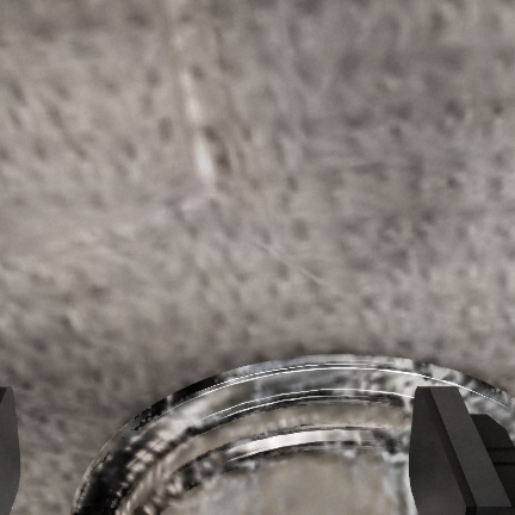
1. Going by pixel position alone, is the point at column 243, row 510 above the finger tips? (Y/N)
N.
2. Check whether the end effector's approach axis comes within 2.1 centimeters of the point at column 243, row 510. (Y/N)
N
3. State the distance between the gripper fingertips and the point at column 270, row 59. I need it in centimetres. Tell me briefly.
roughly 6.8 centimeters
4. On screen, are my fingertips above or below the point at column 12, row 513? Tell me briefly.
In the shot, the fingertips are above the point at column 12, row 513.
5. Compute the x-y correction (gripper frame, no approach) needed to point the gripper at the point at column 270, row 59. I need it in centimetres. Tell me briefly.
You'd move 1.0 centimeters right and 6.5 centimeters up.
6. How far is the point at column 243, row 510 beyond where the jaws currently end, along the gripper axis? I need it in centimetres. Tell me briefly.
About 1.4 centimeters.
